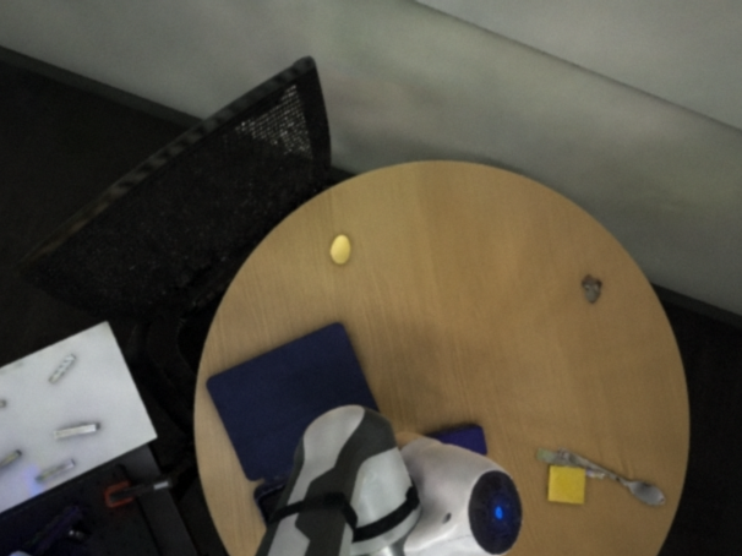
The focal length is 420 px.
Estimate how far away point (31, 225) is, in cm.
141.1
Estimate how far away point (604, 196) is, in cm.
109.3
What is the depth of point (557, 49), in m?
0.690
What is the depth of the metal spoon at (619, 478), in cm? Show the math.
Physical size ≈ 22.3 cm
Endpoints: (558, 448), (664, 501)
Size in pixels = √((664 - 558)² + (501 - 448)²) = 119 px
Distance = focal length × physical size / size in pixels = 420 × 22.3 / 119 = 78.7 cm
